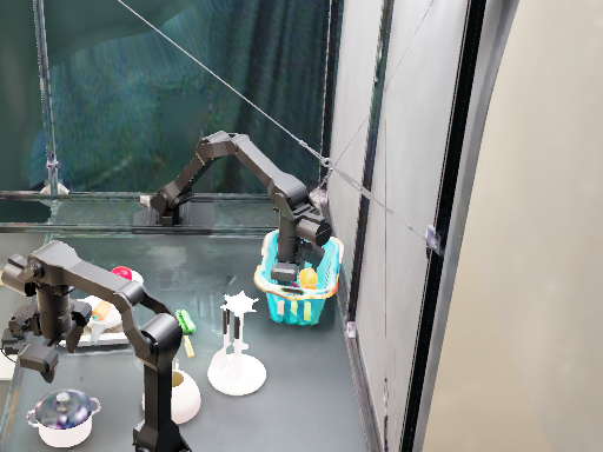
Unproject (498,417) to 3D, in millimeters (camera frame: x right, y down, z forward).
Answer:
(651, 631, 3141)

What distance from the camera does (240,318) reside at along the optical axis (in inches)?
79.03

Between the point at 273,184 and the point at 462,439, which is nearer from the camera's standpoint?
the point at 273,184

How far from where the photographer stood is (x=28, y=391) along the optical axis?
6.635 feet

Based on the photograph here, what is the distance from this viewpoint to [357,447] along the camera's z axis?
194.9cm

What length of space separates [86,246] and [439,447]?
1300 mm

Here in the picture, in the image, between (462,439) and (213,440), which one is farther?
(462,439)

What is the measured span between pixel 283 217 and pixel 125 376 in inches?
19.89

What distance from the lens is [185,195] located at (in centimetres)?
248.8

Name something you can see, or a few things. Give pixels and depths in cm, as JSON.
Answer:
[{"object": "cooking pot", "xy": [73, 437], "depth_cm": 188.4}, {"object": "cookware", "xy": [65, 411], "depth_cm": 187.7}]

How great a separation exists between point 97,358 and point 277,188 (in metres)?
0.555

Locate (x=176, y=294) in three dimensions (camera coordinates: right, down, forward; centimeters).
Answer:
(-30.8, 16.9, 233.6)

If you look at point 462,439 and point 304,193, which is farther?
point 462,439

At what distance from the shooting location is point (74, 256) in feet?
5.535

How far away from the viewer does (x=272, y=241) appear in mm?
2344

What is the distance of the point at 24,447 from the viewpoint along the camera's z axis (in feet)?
6.197

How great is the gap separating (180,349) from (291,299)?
0.908 feet

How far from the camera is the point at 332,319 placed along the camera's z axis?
2.296 metres
